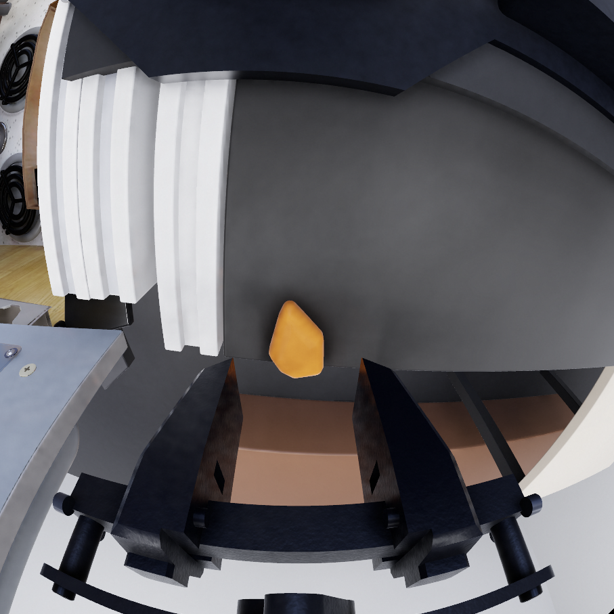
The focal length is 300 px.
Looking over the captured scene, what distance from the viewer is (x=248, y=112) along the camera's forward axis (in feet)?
0.22

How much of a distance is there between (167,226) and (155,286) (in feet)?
3.52

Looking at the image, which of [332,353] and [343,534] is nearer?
[343,534]

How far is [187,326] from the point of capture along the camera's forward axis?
10.0cm

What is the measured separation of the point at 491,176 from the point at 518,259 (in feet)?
0.10

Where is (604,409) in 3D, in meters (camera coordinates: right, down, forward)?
(0.766, 0.266, 0.479)

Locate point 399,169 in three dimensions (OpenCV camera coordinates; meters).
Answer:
(0.026, -0.038, 0.075)

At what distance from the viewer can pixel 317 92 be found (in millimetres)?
65

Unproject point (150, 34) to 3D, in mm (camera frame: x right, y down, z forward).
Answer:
(-39, -69, 47)

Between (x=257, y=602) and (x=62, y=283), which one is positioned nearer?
(x=257, y=602)

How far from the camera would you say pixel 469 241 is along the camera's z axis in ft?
0.28

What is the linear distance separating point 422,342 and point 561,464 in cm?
95.8

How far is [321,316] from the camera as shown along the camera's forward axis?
0.10 metres

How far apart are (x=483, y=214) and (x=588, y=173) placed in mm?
57

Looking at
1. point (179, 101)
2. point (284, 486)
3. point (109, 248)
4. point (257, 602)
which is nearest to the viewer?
point (257, 602)

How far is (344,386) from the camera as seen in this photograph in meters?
1.25

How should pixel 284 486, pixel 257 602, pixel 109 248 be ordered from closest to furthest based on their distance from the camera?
pixel 257 602, pixel 109 248, pixel 284 486

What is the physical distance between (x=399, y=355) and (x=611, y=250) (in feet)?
0.38

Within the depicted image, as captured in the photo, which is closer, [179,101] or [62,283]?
[179,101]

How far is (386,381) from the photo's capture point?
2.81 inches

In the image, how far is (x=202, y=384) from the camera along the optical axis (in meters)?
0.07

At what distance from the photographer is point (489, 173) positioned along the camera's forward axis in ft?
0.24
